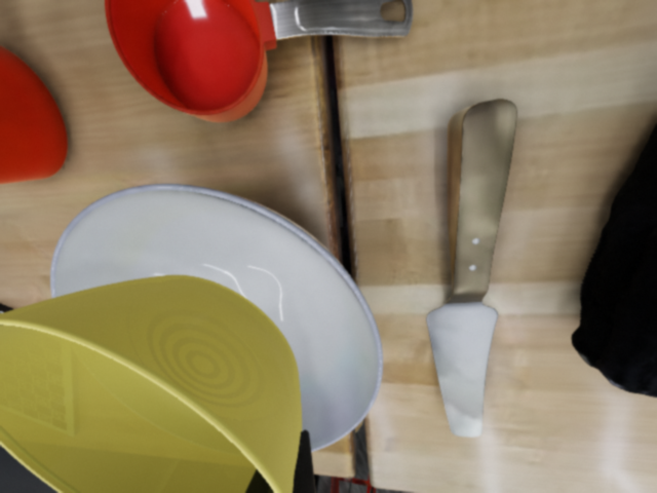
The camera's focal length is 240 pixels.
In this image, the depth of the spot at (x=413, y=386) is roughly 21.7 centimeters.
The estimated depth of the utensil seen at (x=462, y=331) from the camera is 18.5 centimeters.
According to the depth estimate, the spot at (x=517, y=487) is 25.1 centimeters from the camera.
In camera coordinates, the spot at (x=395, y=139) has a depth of 14.2 centimeters.
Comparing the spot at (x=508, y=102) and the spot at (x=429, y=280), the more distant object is the spot at (x=429, y=280).
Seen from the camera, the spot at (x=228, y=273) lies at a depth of 18.1 centimeters.
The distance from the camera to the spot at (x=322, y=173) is 15.5 centimeters.
